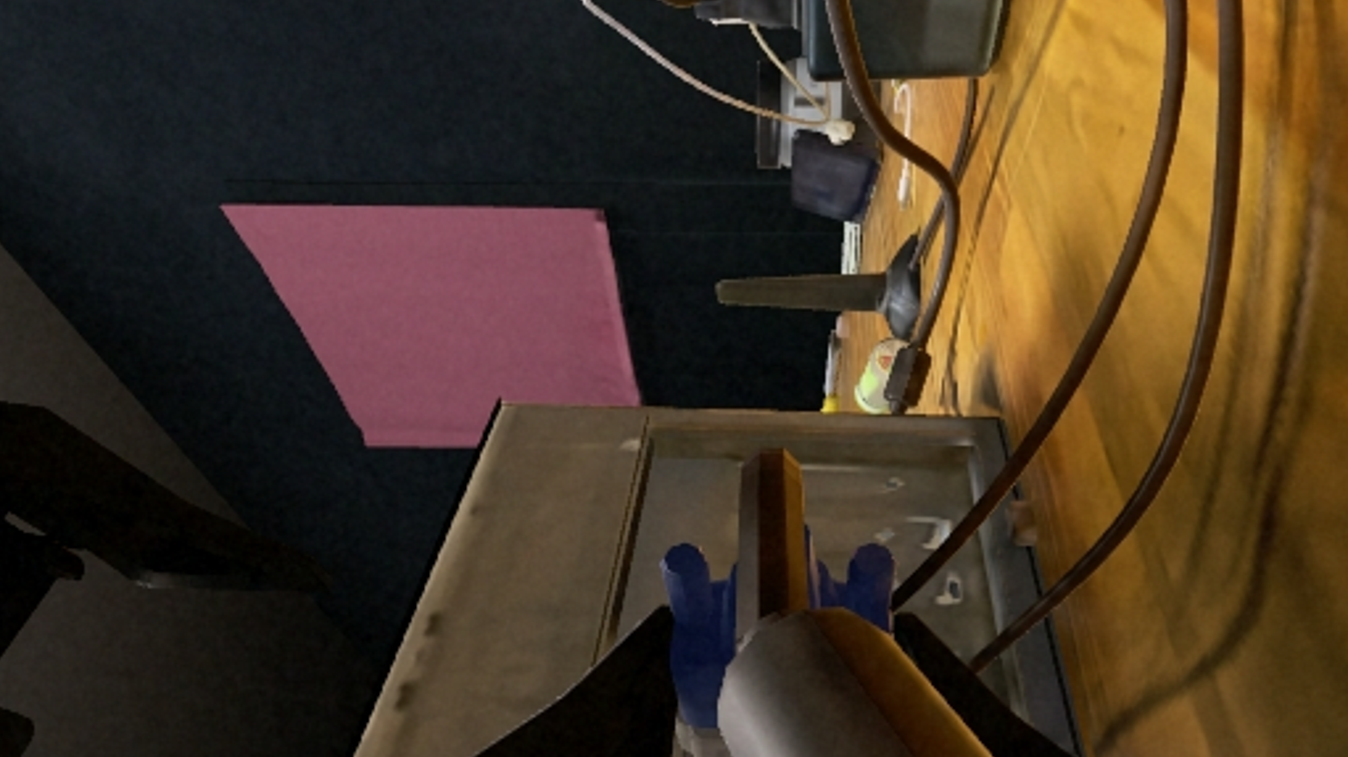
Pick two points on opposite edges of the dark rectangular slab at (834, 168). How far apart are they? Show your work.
True span: about 7.9 cm
Opposite edges: (791, 156), (878, 180)
Apparent span = sqrt((878 - 791)^2 + (180 - 156)^2) = 90 px
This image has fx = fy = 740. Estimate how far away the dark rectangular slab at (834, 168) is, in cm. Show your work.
Distance from the camera = focal length * true span / apparent span = 740 * 7.9 / 90 = 65.0 cm
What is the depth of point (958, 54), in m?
0.256
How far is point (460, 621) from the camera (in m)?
0.205
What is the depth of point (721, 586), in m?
0.112
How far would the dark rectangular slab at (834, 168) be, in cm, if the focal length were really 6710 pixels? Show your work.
Distance from the camera = focal length * true span / apparent span = 6710 * 7.9 / 90 = 589.0 cm
